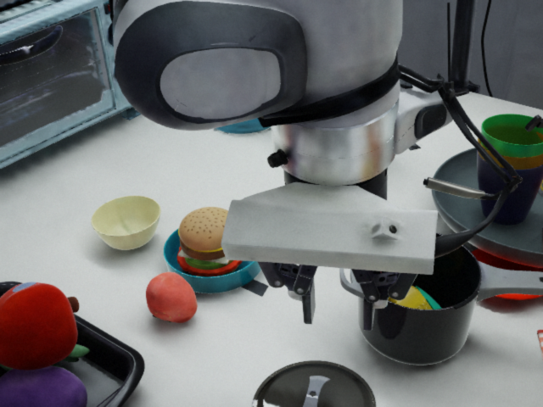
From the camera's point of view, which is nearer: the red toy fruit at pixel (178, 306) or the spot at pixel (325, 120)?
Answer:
The spot at pixel (325, 120)
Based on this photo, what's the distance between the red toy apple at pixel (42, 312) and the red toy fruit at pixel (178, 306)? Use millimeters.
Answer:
About 154mm
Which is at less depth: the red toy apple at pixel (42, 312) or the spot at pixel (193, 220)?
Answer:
The red toy apple at pixel (42, 312)
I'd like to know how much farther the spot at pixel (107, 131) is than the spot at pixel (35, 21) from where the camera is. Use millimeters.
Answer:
About 166mm
